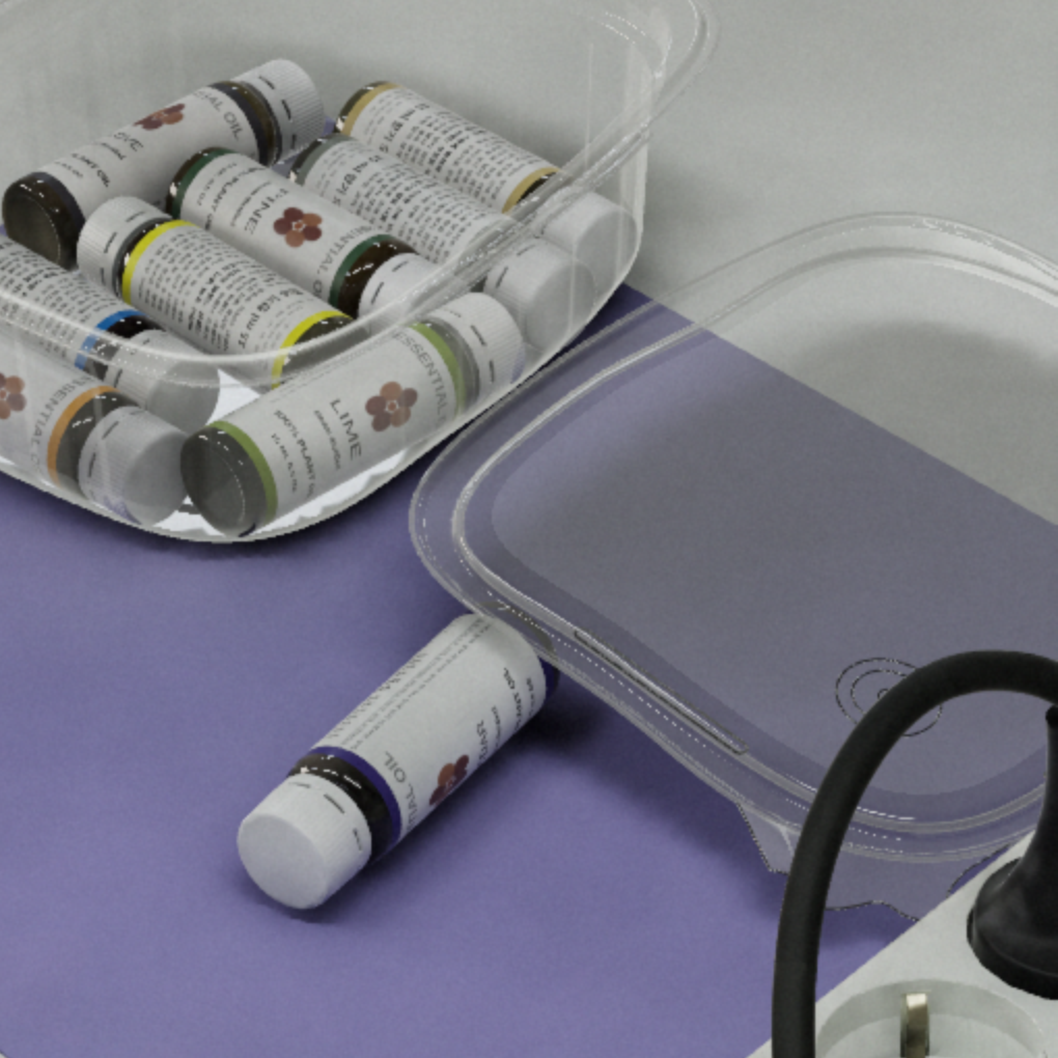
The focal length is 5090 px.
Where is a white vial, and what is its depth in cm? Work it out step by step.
Location: (467, 689)
Edges: (384, 682), (468, 776)
Size in pixels = sqrt((468 - 384)^2 + (776 - 682)^2) = 126 px
True size ≈ 2.4 cm
Distance = focal length * true size / size in pixels = 5090 * 2.4 / 126 = 97.0 cm
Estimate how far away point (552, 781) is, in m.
0.977
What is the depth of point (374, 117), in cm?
113.7
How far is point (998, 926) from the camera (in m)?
0.865
